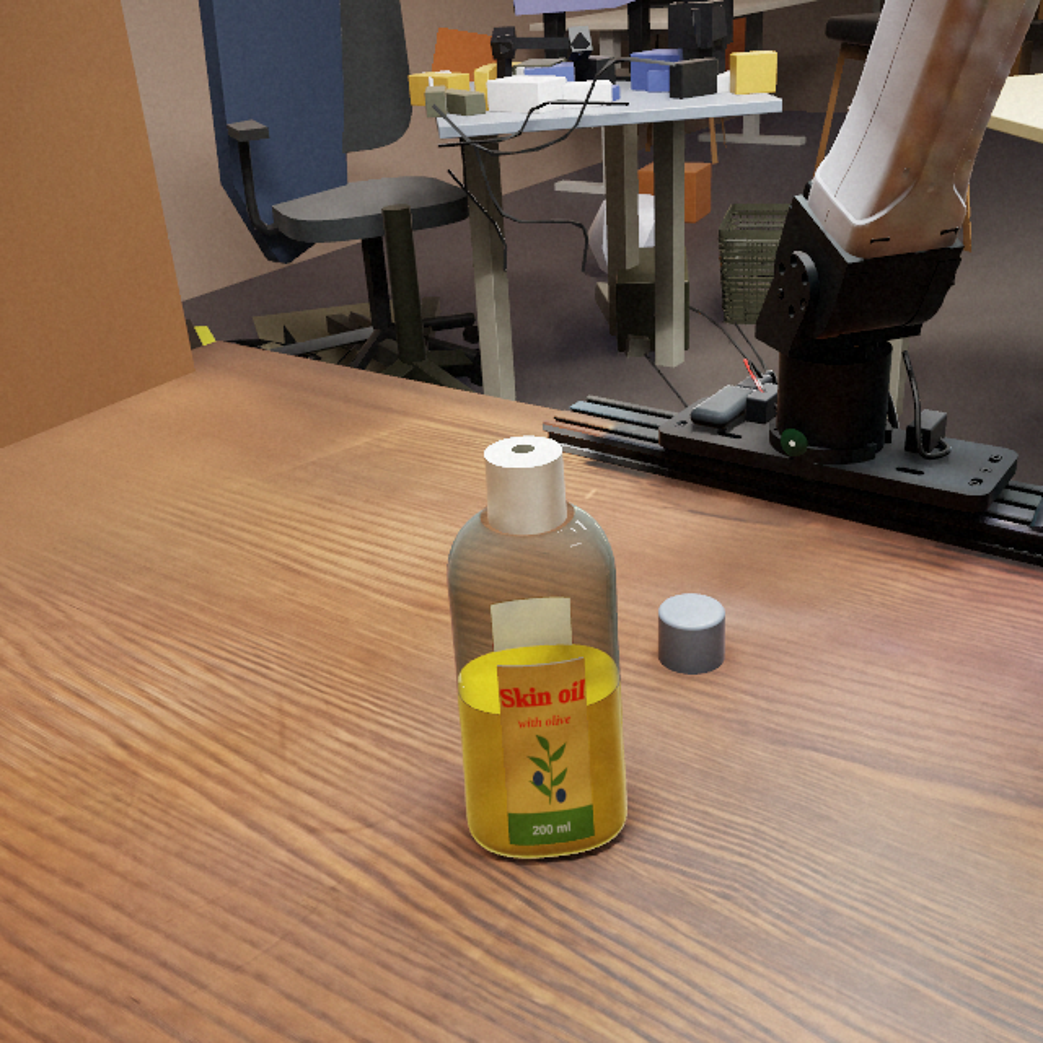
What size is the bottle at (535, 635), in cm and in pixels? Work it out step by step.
Real size: about 15.9 cm
Edge pixels: (522, 437), (550, 856)
Size in the image = sqrt((550 - 522)^2 + (856 - 437)^2) = 420 px
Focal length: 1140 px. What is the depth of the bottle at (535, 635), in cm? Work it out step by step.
Depth = focal length * real size / size in the image = 1140 * 15.9 / 420 = 43.2 cm
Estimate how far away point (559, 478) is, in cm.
38.1
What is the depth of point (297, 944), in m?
0.407
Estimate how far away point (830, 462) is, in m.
0.647
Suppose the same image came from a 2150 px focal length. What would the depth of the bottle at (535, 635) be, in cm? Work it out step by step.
Depth = focal length * real size / size in the image = 2150 * 15.9 / 420 = 81.4 cm
